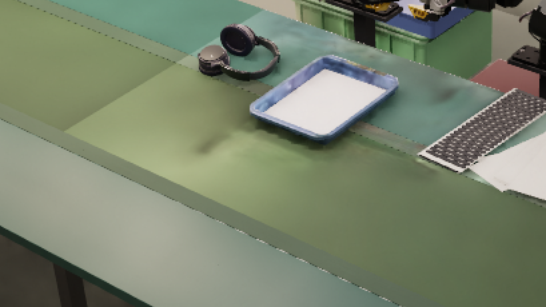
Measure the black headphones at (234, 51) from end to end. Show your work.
Real size: about 19.8 cm
Opposite edges: (205, 47), (280, 58)
Size in pixels = sqrt((280 - 205)^2 + (58 - 47)^2) = 76 px
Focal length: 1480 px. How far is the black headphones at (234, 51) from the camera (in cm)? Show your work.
Distance from the camera = focal length * real size / size in pixels = 1480 * 19.8 / 76 = 385.6 cm
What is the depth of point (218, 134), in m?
3.58
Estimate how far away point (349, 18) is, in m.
5.04
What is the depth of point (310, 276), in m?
3.09
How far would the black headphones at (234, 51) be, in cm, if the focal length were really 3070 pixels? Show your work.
Distance from the camera = focal length * real size / size in pixels = 3070 * 19.8 / 76 = 799.8 cm
